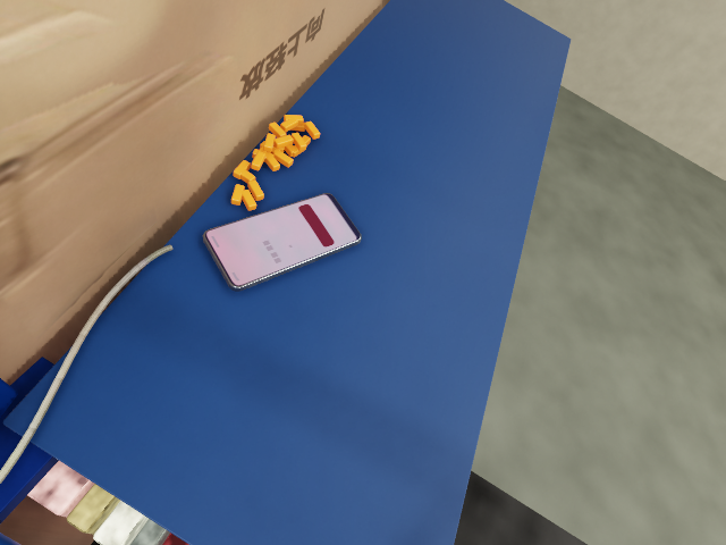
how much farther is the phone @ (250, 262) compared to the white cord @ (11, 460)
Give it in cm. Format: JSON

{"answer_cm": 13.1}

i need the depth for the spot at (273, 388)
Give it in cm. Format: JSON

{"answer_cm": 39.2}

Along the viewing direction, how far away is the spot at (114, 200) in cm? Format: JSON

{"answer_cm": 37.0}

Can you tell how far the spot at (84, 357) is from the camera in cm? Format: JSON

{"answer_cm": 36.3}

